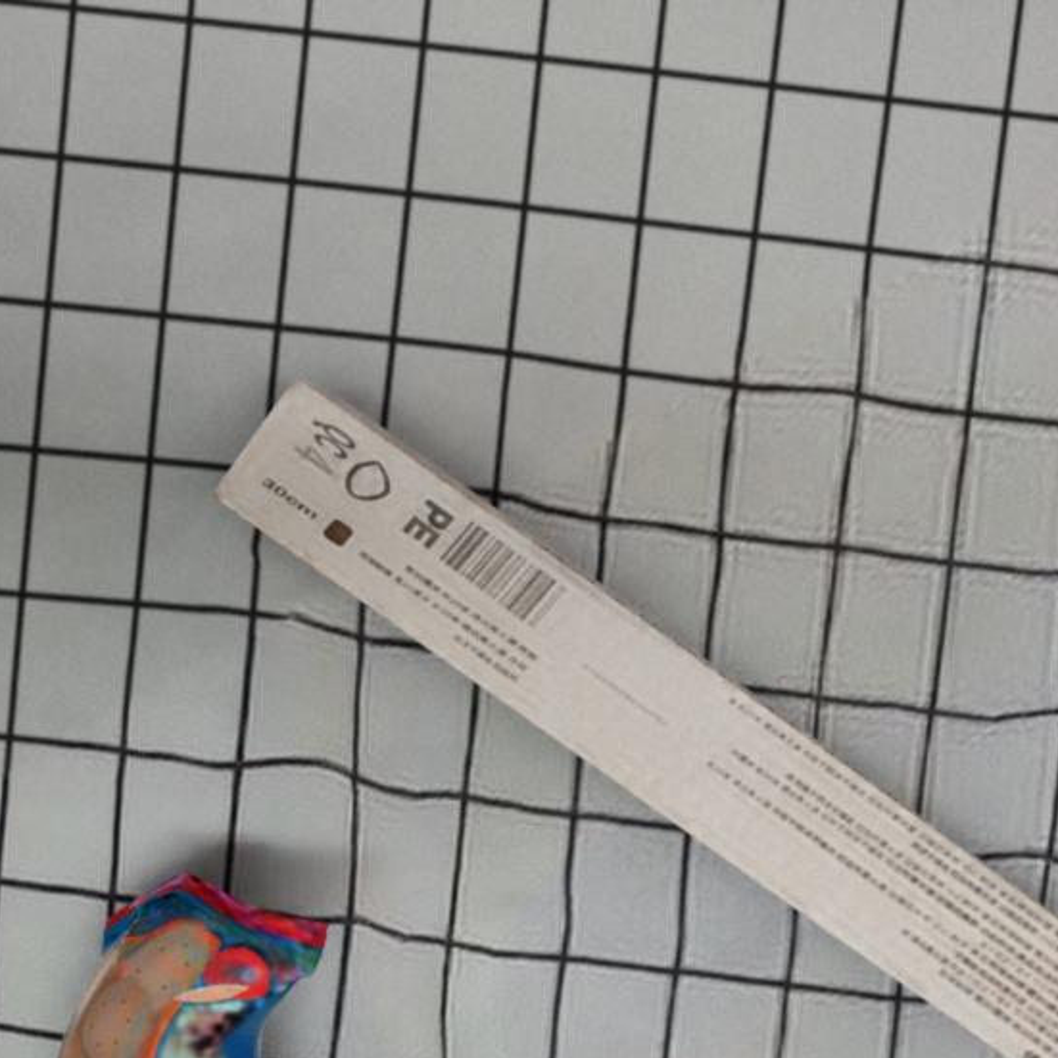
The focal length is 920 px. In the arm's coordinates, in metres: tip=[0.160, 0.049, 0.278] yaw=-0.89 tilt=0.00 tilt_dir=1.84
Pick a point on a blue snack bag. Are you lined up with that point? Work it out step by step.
Blue snack bag: at (173, 1010)
Going straight down, the gripper lands at: (521, 656)
Gap right in the image ≈ -0.097 m
Gap up in the image ≈ -0.099 m
Image right, in the arm's axes = (cos(yaw), sin(yaw)) = (cos(-0.89), sin(-0.89)) = (0.629, -0.777)
Image up, in the arm's axes = (-sin(yaw), cos(yaw)) = (0.777, 0.629)
Move = gap right × image right + gap up × image up = -0.097 × (0.629, -0.777) + (-0.099) × (0.777, 0.629) = (-0.138, 0.013) m
Goal = tip + move = (0.160, 0.049) + (-0.138, 0.013) = (0.022, 0.062) m
Length of the move = √((-0.138)² + 0.013²) = 0.139 m
Lined up (within 0.02 m)? 0.139 ≥ 0.02, so no
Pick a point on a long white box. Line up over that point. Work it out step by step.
Long white box: at (317, 502)
Going straight down, the gripper lands at: (521, 656)
Gap right in the image ≈ -0.057 m
Gap up in the image ≈ 0.044 m
Image right, in the arm's axes = (cos(yaw), sin(yaw)) = (cos(-0.89), sin(-0.89)) = (0.629, -0.777)
Image up, in the arm's axes = (-sin(yaw), cos(yaw)) = (0.777, 0.629)
Move = gap right × image right + gap up × image up = -0.057 × (0.629, -0.777) + 0.044 × (0.777, 0.629) = (-0.002, 0.072) m
Goal = tip + move = (0.160, 0.049) + (-0.002, 0.072) = (0.158, 0.121) m
Length of the move = √((-0.002)² + 0.072²) = 0.072 m
Lined up before moving (within 0.02 m)? 0.072 ≥ 0.02, so no
